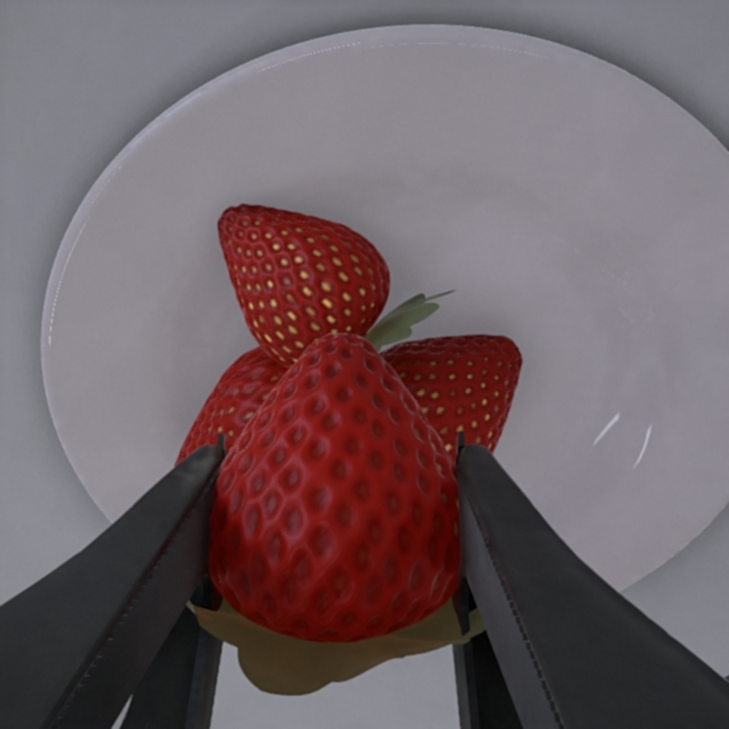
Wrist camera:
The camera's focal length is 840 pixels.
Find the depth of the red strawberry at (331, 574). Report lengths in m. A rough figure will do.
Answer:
0.09 m.
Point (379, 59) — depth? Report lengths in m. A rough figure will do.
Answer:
0.14 m.
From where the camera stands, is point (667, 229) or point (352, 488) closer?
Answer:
Point (352, 488).
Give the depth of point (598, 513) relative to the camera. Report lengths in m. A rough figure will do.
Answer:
0.20 m.
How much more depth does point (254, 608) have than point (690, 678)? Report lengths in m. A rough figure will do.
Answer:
0.03 m.
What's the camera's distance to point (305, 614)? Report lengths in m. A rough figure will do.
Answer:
0.09 m.
